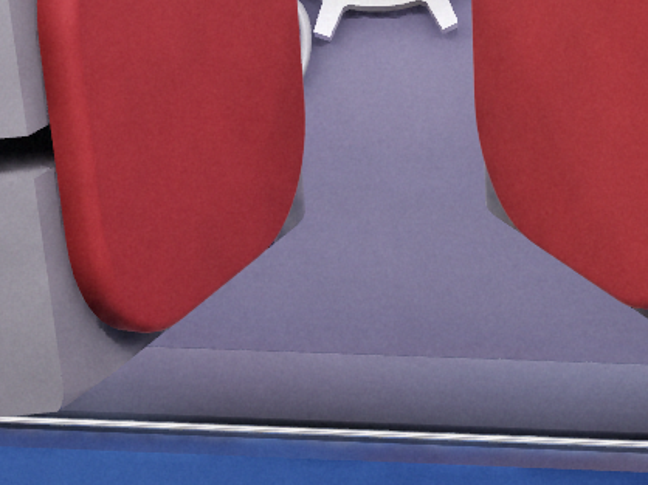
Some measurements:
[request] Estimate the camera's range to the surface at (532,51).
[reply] The surface at (532,51) sits about 11.9 cm away.
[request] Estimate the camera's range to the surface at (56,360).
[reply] The surface at (56,360) sits about 10.7 cm away.
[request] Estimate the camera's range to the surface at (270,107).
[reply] The surface at (270,107) sits about 12.5 cm away.
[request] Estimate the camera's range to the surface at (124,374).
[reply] The surface at (124,374) sits about 22.1 cm away.
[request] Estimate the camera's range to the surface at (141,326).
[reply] The surface at (141,326) sits about 11.1 cm away.
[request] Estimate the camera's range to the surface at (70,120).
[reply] The surface at (70,120) sits about 10.3 cm away.
